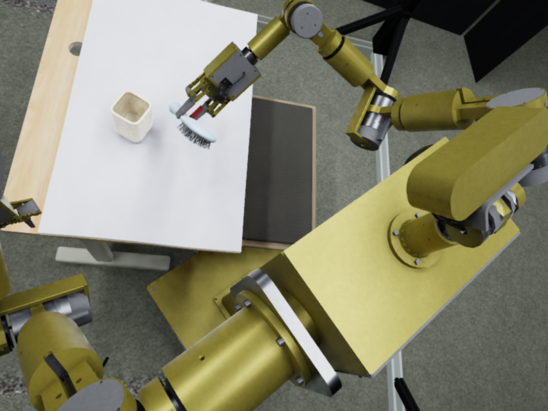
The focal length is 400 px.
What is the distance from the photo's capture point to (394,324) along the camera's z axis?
44.9 centimetres

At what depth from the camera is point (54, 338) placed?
496 millimetres

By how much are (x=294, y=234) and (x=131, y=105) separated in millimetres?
650

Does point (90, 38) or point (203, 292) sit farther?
point (203, 292)

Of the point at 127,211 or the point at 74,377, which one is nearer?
the point at 74,377

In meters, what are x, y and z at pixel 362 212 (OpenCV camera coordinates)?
(0.106, 0.009, 0.483)

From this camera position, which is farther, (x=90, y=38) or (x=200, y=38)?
(x=200, y=38)

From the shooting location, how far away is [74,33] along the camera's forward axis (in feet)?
3.75

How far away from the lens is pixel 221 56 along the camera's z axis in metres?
0.89

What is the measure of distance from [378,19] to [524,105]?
1636 millimetres

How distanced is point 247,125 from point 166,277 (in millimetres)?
594

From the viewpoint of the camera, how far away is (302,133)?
1.49 metres

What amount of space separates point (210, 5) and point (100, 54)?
0.39 meters

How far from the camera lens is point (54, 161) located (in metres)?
1.00

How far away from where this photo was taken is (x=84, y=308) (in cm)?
66.2

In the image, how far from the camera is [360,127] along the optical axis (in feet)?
3.14

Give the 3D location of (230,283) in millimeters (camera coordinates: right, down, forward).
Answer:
(-153, 278, 1417)
